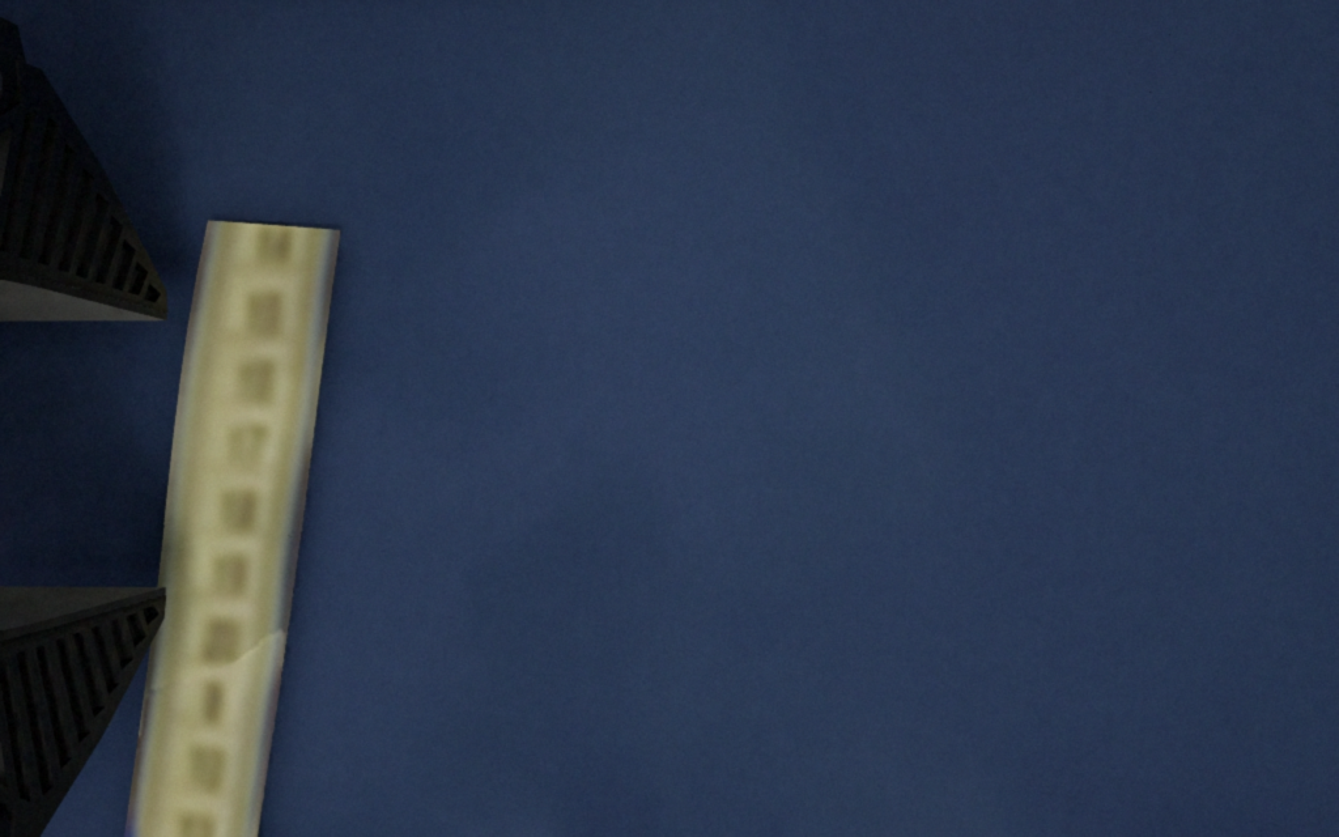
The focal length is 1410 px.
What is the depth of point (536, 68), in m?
0.217
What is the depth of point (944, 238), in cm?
21.4
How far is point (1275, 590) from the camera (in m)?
0.211
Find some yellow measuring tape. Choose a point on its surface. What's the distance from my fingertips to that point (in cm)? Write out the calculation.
Where the fingertips would meet: pixel (75, 453), depth ≈ 20.1 cm
Yellow measuring tape: pixel (245, 483), depth ≈ 21.4 cm
Ahead = object depth - fingertip depth = 21.4 - 20.1 = 1.3 cm
Right of the fingertips ≈ 2.0 cm
Down from the fingertips ≈ 0.5 cm
Straight-line distance = √(ahead² + right² + down²) = √(1.3² + 2.0² + 0.5²) = 2.4 cm
